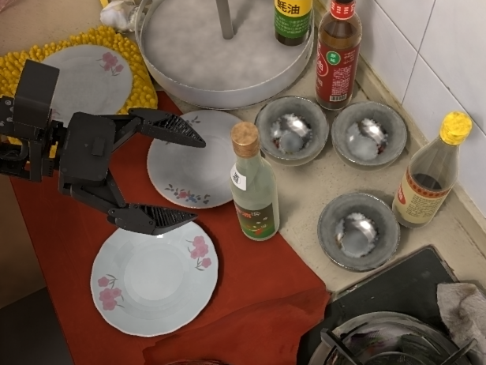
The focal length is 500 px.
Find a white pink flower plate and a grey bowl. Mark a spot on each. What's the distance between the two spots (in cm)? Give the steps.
White pink flower plate: pixel (173, 287), depth ≈ 69.2 cm
Grey bowl: pixel (368, 141), depth ≈ 79.5 cm
Difference in the image plane ≈ 35.1 cm
Depth difference = 79.5 - 69.2 = 10.3 cm
Straight-line distance = √(difference in the image plane² + depth difference²) = √(35.1² + 10.3²) = 36.6 cm
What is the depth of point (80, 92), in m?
0.820
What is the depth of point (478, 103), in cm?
60.2
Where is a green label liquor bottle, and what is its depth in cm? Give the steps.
Location: (263, 223)
Edge pixels: (233, 201), (276, 192)
Size in pixels = √((276 - 233)² + (201 - 192)²) = 44 px
True size ≈ 5.6 cm
Distance from the camera = focal length × true size / size in pixels = 500 × 5.6 / 44 = 63.6 cm
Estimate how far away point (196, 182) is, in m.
0.761
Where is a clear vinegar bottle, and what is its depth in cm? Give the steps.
Location: (428, 176)
Edge pixels: (411, 158), (456, 180)
Size in pixels = √((456 - 411)² + (180 - 158)²) = 50 px
True size ≈ 6.2 cm
Distance from the camera = focal length × true size / size in pixels = 500 × 6.2 / 50 = 62.0 cm
